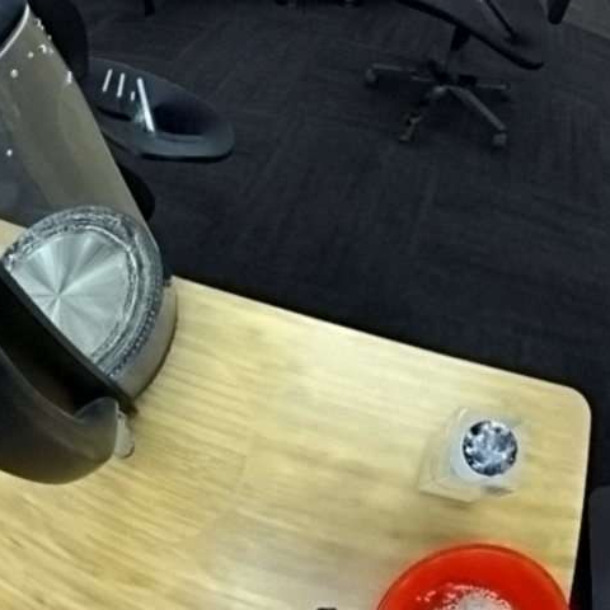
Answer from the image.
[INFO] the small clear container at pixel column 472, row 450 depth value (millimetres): 202
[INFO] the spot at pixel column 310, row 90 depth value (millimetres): 1660
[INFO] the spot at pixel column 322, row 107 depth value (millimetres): 1610
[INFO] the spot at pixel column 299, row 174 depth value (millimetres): 1447
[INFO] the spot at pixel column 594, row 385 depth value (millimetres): 1081
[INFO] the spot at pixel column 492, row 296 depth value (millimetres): 1223
